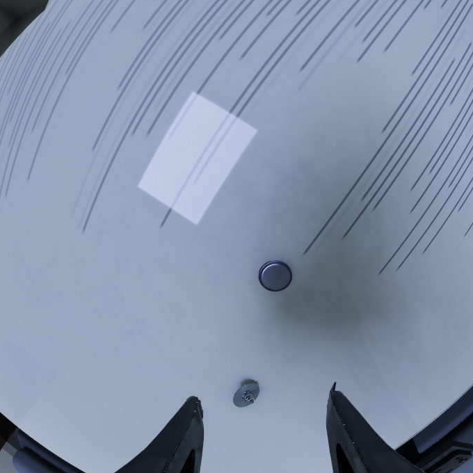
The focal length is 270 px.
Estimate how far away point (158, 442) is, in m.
0.058
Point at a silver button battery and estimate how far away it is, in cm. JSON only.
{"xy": [270, 274], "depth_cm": 15.8}
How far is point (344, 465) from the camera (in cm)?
6.9
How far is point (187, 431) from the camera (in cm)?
6.7
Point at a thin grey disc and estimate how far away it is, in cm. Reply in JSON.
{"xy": [243, 400], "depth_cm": 18.3}
